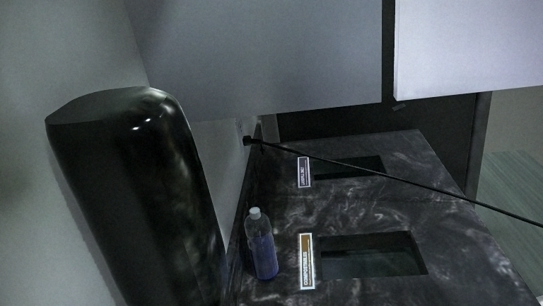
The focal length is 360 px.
### At what distance from the camera does the surface at <357, 254> appear? A rough figure will do.
102 centimeters

### At what distance from the camera does the surface at <433, 287> appear? A rough figure will do.
76 centimeters

### At what distance from the camera does the plastic bottle located at <254, 228> appear? A rough figure will do.
77 centimeters

